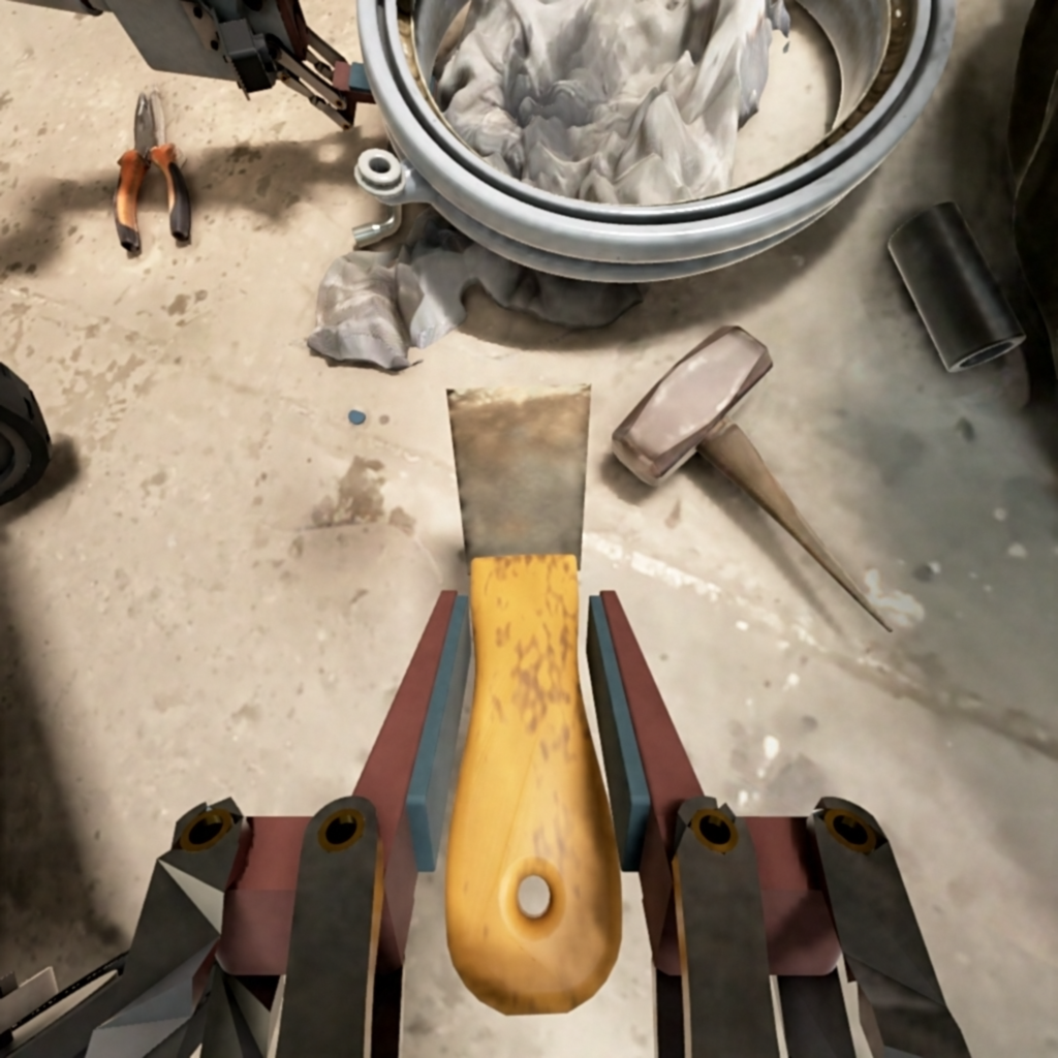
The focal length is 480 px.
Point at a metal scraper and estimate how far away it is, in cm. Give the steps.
Pixel: (523, 630)
Opposite edges: (513, 386), (537, 1014)
Size in the image = √((537 − 513)² + (1014 − 386)²) = 628 px
Real size ≈ 17.9 cm
Depth = focal length × real size ÷ size in the image = 480 × 17.9 ÷ 628 = 13.7 cm
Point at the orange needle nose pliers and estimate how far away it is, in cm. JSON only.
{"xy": [136, 161], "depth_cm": 41.1}
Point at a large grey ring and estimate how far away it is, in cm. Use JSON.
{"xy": [735, 228], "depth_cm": 25.3}
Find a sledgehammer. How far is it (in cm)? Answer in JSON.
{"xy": [697, 390], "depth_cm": 27.2}
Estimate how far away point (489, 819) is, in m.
0.10
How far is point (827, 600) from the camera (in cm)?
27.9
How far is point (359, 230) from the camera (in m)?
0.36
